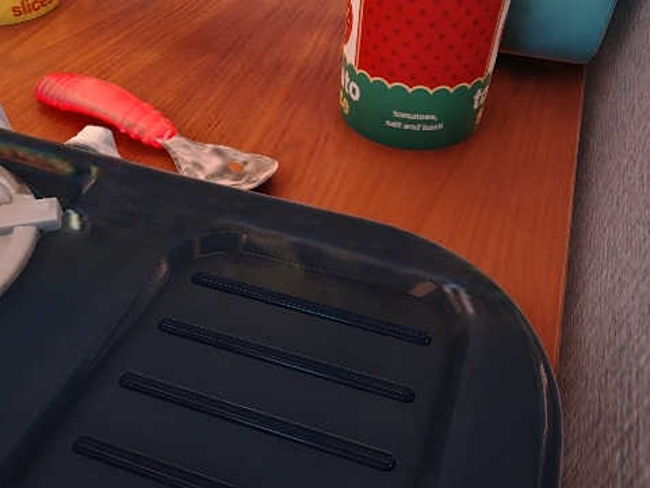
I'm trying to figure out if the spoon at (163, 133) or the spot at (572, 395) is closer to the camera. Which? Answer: the spot at (572, 395)
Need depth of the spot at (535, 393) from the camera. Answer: 0.13 m
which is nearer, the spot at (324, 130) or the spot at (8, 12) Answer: the spot at (324, 130)
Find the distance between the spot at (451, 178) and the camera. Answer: 0.25 m
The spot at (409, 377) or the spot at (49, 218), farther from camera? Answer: the spot at (49, 218)
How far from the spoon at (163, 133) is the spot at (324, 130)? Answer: 0.07 m
